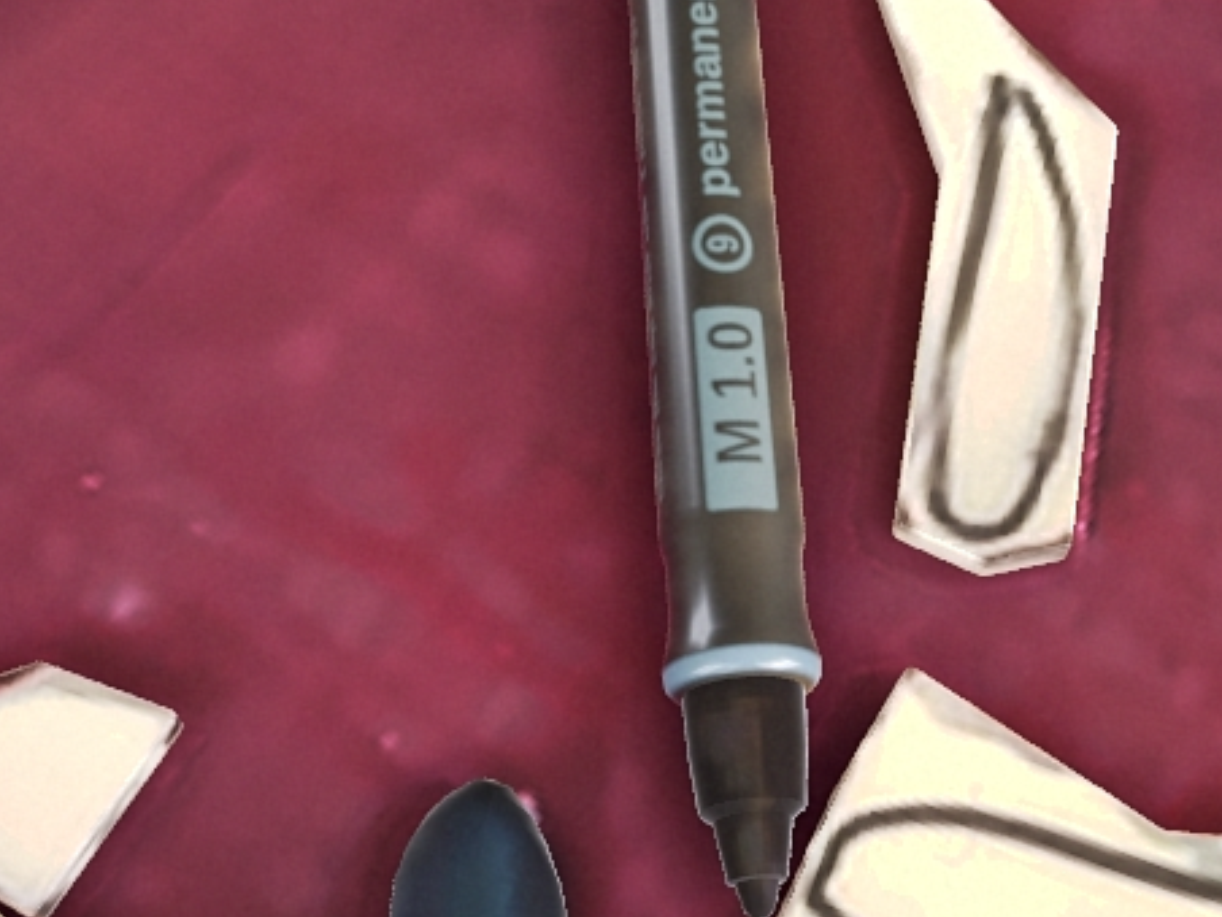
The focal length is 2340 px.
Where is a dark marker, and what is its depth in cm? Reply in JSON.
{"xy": [742, 691], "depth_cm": 22.5}
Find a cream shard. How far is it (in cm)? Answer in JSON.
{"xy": [41, 804], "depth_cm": 22.4}
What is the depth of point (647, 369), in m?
0.25
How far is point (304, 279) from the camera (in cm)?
25.4
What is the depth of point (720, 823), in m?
0.22
